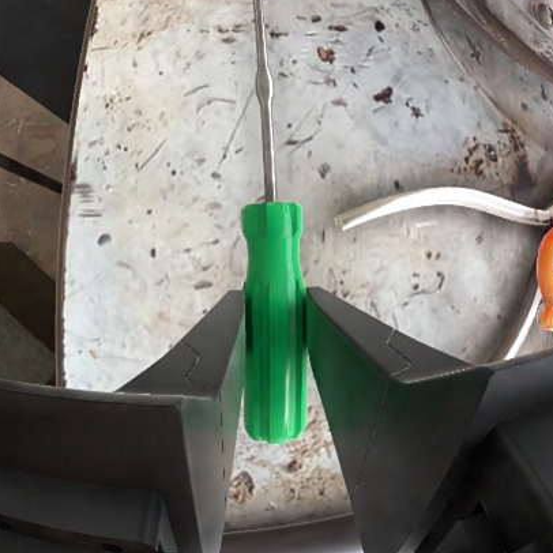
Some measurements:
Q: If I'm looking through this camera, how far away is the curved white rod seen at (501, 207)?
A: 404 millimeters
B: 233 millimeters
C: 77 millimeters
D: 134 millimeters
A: D
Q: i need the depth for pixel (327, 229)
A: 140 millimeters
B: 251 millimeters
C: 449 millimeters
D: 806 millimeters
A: A
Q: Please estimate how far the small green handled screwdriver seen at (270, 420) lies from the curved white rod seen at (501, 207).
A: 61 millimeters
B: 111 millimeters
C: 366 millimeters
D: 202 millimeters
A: B
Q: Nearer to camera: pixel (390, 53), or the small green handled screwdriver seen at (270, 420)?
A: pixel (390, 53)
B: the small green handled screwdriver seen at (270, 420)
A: B
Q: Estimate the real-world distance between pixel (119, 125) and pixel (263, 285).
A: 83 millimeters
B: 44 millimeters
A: A
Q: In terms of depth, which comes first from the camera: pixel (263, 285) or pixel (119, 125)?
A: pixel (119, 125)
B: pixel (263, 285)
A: B
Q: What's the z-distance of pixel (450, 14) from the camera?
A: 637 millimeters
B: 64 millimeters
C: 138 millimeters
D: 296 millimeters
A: C
